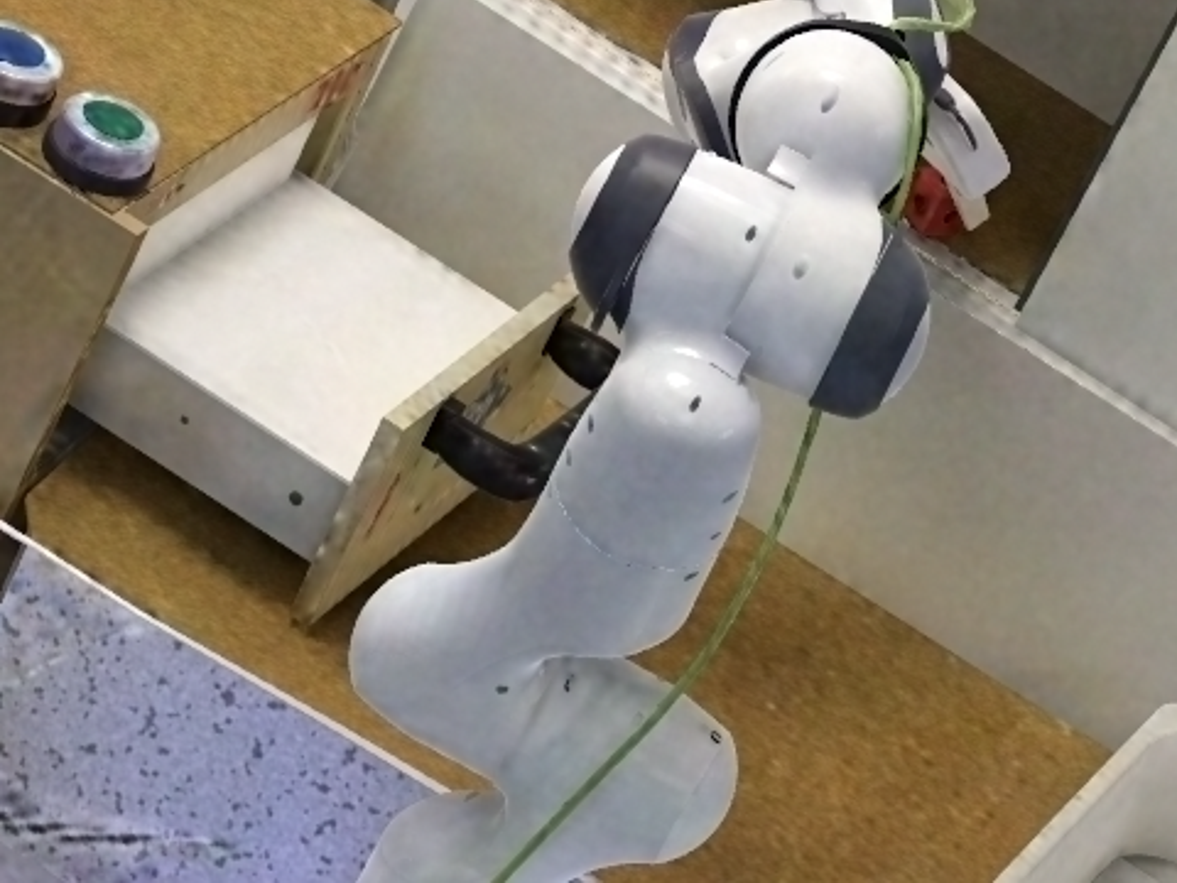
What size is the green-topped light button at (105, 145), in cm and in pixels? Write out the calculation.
Physical size ≈ 7.3 cm
Edge pixels: (49, 122), (154, 165)
Apparent size = √((154 − 49)² + (165 − 122)²) = 113 px
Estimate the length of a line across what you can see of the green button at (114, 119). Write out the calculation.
Physical size ≈ 4.0 cm
Edge pixels: (83, 110), (143, 129)
Apparent size = √((143 − 83)² + (129 − 110)²) = 63 px
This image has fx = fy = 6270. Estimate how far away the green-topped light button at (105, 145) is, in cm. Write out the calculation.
Distance = focal length × physical size ÷ apparent size = 6270 × 7.3 ÷ 113 = 405.1 cm
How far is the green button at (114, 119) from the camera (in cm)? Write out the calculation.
Distance = focal length × physical size ÷ apparent size = 6270 × 4.0 ÷ 63 = 398.1 cm
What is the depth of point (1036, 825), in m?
4.219
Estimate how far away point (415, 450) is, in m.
4.037
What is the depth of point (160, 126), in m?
4.058
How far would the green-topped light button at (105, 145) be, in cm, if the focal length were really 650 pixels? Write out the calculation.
Distance = focal length × physical size ÷ apparent size = 650 × 7.3 ÷ 113 = 42.0 cm
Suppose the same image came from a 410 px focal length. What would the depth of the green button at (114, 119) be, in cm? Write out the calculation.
Distance = focal length × physical size ÷ apparent size = 410 × 4.0 ÷ 63 = 26.0 cm
